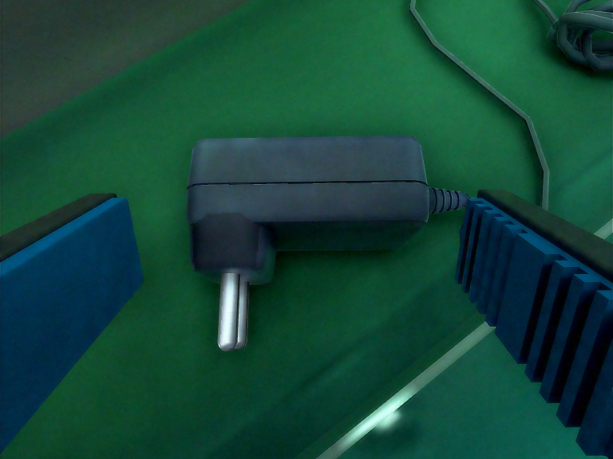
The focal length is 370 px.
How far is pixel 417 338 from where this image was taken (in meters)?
0.114

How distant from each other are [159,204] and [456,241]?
4.03 inches

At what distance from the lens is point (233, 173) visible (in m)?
0.092

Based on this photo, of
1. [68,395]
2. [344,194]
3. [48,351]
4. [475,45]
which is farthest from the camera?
[475,45]

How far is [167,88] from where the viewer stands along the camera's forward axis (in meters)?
0.140

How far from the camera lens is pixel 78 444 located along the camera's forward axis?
10.7 cm

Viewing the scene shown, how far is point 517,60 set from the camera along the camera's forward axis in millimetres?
141

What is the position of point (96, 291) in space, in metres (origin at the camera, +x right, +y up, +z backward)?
(-0.039, -0.012, -0.069)

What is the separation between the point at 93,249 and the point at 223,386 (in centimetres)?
6.3

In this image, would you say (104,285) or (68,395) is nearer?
(104,285)

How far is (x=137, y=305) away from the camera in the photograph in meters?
0.118

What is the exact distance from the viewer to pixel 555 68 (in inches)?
5.52

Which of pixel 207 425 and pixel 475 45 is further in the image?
pixel 475 45

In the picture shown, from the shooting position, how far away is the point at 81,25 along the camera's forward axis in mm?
148

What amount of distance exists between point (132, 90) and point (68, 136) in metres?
0.029

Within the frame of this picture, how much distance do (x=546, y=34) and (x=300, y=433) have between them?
0.564 ft

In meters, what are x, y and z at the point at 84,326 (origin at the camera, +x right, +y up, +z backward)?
(-0.039, -0.017, -0.065)
